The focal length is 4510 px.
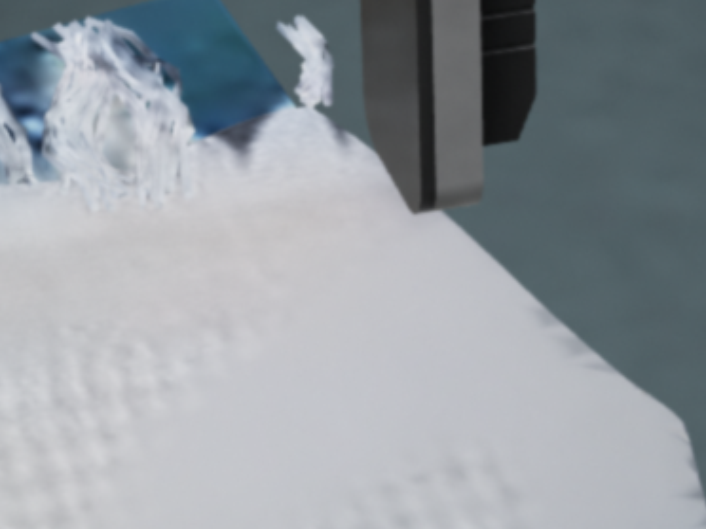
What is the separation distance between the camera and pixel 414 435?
3.348 feet

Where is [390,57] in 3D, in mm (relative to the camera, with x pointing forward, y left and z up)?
(461, -4, 21)

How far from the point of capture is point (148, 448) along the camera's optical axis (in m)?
1.015

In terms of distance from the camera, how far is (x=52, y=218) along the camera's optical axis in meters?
1.080

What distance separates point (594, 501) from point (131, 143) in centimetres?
17.2

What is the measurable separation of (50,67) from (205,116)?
4.4 centimetres

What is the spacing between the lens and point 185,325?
1.049 meters

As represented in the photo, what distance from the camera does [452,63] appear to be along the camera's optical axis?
451mm

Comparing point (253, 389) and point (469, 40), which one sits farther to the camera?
point (253, 389)

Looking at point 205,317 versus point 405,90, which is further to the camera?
point 205,317

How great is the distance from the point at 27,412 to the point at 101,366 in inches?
0.91

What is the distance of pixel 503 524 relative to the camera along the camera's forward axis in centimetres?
99.8

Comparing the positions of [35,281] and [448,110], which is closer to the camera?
[448,110]

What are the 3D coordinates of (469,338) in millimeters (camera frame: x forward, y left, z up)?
(1048, -27, -17)

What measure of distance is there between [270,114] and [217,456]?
130mm

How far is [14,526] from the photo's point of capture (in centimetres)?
99.4

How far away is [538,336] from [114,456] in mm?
106

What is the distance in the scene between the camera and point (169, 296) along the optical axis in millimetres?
1057

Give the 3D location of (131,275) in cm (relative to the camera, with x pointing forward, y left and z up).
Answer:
(106.3, 5.2, -0.3)

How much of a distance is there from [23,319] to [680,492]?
16.0 centimetres

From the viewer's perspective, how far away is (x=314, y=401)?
102.9 cm
